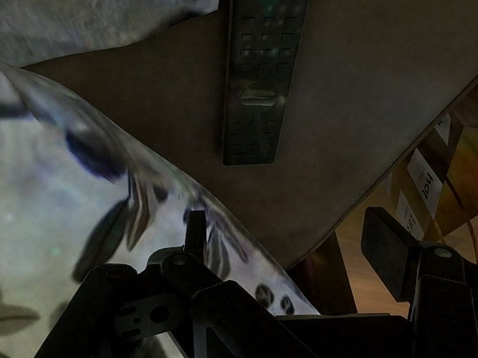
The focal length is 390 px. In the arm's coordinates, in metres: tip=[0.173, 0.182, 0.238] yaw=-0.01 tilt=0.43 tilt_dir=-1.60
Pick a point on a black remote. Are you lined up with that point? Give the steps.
Black remote: pixel (251, 30)
Spot straight below the gripper: (253, 48)
Gap right in the image ≈ -0.002 m
Gap up in the image ≈ 0.014 m
Image right, in the arm's axes = (cos(yaw), sin(yaw)) = (cos(-0.01), sin(-0.01)) = (1.000, -0.010)
Image up, in the arm's axes = (-sin(yaw), cos(yaw)) = (0.010, 1.000)
Move = gap right · image right + gap up · image up = -0.002 · (1.000, -0.010) + 0.014 · (0.010, 1.000) = (-0.002, 0.014) m
Goal = tip + move = (0.173, 0.182) + (-0.002, 0.014) = (0.171, 0.196) m
Distance to move = √((-0.002)² + 0.014²) = 0.014 m
Lined up (within 0.02 m)? 0.014 < 0.02, so yes
